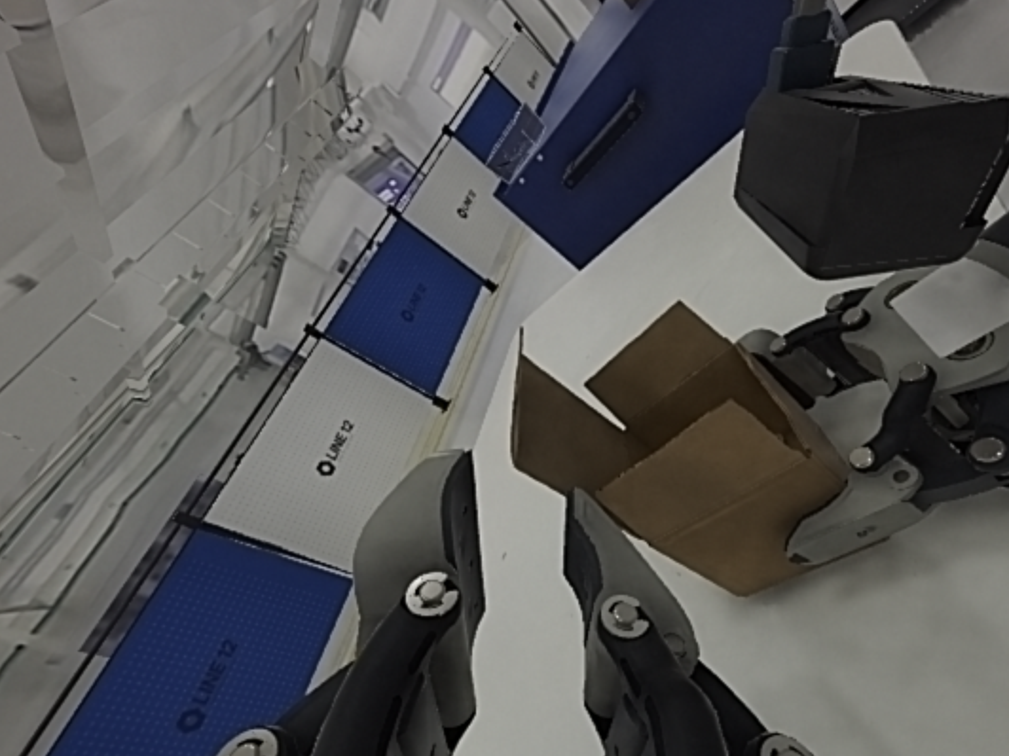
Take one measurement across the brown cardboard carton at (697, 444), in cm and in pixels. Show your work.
Real size ≈ 10.0 cm
Endpoints: (642, 539), (751, 353)
Size in the image = sqrt((751 - 642)^2 + (539 - 353)^2) = 216 px
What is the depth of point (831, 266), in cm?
10.0
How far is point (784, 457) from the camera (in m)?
0.154
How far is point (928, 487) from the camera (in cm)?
14.7
